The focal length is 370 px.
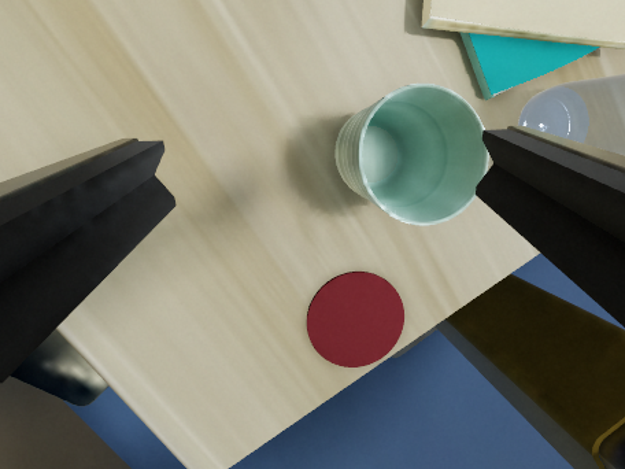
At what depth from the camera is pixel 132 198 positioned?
0.098 metres

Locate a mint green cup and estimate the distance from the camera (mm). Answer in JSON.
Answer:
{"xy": [388, 157], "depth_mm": 314}

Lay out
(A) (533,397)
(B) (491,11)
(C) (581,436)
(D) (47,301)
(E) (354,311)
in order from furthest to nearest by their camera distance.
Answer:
(A) (533,397) > (C) (581,436) > (E) (354,311) > (B) (491,11) > (D) (47,301)

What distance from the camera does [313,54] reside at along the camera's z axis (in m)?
0.292

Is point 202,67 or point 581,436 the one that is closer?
point 202,67

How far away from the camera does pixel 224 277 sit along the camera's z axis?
32.3 centimetres

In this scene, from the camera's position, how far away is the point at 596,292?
62mm

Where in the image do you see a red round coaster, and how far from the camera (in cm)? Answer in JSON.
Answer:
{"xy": [366, 307], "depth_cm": 34.3}

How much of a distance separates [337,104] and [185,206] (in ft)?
0.490

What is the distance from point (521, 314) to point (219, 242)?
0.526m

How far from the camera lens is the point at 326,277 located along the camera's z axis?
0.335 m

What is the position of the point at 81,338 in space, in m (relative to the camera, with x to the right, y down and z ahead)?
(-0.184, 0.082, 0.319)

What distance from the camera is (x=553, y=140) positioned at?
84 mm

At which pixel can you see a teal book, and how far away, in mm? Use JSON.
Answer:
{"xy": [495, 73], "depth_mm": 297}

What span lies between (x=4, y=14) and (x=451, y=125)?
31.6 cm

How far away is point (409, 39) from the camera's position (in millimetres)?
298

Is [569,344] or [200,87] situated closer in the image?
[200,87]

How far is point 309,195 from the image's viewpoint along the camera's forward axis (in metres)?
0.317

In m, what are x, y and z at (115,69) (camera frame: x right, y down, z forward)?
(-0.145, -0.123, 0.277)

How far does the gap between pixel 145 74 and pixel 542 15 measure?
1.024 ft
